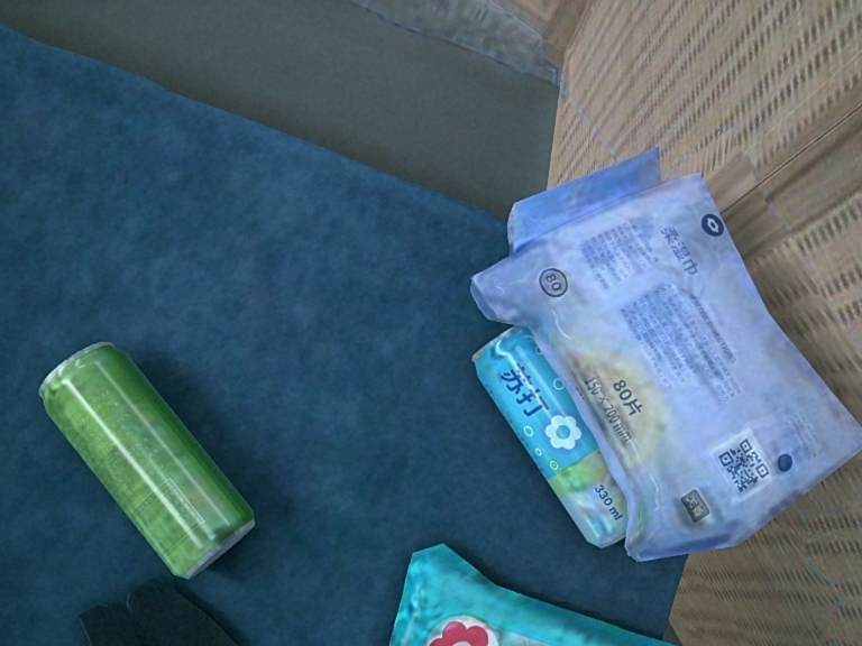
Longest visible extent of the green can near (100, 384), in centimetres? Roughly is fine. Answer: 15 cm
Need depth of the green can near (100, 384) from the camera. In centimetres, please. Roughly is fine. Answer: 56 cm
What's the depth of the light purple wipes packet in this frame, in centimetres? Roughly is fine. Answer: 58 cm
